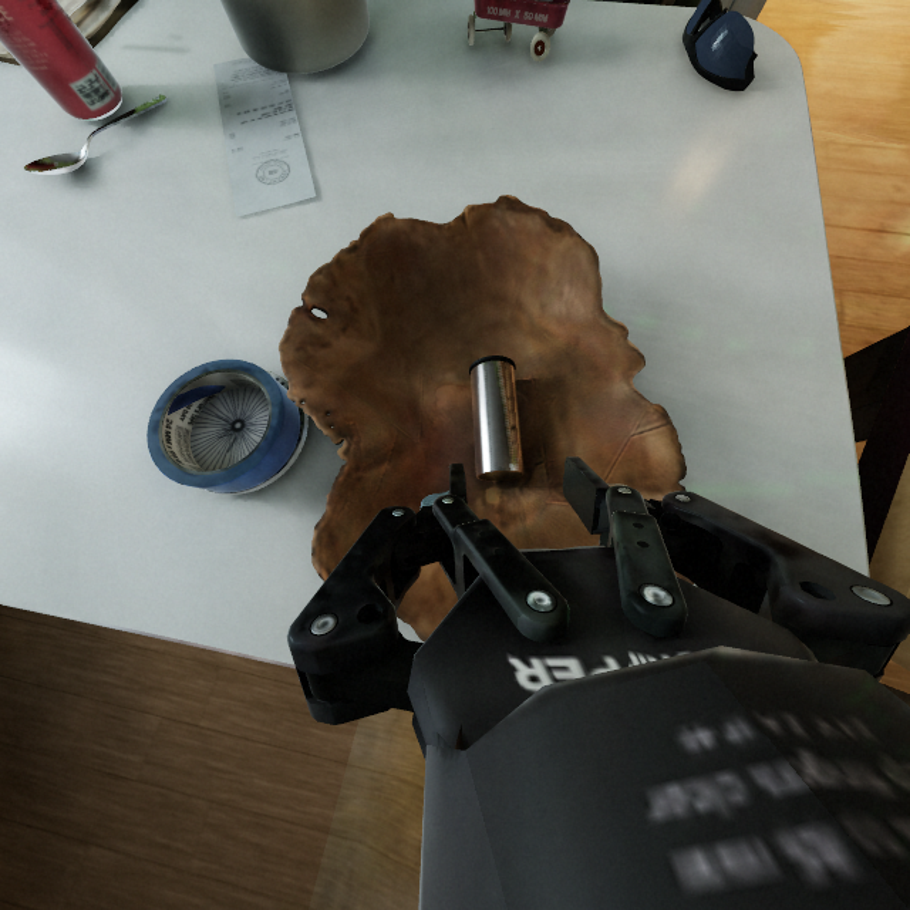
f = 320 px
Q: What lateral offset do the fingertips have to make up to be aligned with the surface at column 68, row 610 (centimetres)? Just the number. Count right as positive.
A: -29.9
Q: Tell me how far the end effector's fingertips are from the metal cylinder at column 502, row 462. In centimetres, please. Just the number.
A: 3.1
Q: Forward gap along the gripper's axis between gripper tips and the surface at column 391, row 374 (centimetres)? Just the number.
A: 9.1
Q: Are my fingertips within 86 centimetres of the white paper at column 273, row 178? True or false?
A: true
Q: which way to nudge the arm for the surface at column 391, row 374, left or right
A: left
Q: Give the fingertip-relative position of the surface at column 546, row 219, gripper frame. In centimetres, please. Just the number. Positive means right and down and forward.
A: [4.0, -14.8, 13.4]
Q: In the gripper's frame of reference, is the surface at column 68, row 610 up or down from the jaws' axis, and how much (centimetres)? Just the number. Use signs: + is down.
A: 11.1
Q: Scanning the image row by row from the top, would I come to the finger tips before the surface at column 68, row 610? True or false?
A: true
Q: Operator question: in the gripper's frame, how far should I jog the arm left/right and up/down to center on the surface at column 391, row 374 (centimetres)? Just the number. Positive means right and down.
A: [-7.6, -4.0]
